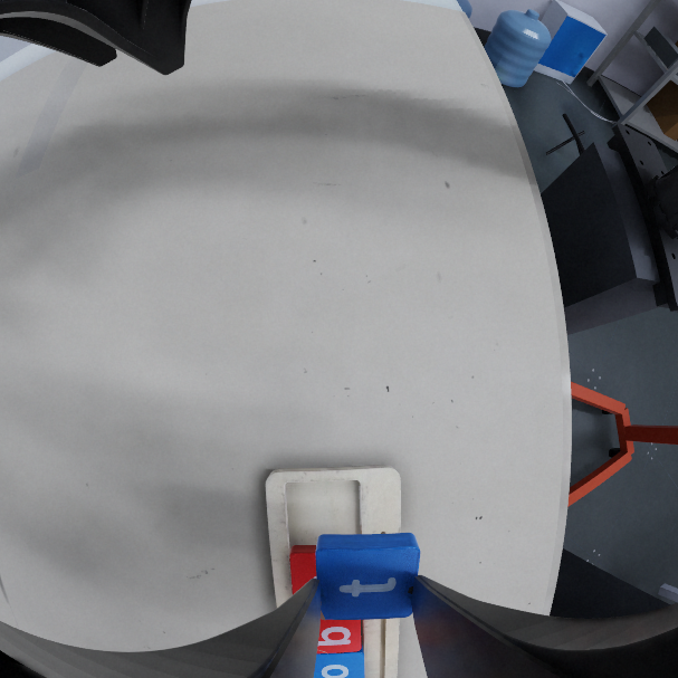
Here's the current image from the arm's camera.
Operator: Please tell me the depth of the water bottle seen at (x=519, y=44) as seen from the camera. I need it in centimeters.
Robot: About 95.5 centimeters.
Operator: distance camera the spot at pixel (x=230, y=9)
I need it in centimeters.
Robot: About 21.3 centimeters.
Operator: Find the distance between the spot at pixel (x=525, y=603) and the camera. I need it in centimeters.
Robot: About 14.3 centimeters.
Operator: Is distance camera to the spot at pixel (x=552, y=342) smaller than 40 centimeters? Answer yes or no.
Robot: Yes.
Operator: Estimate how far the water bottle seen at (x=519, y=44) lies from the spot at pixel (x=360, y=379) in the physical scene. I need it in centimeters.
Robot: About 169.7 centimeters.
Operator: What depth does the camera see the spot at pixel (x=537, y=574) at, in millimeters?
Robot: About 147 millimeters.
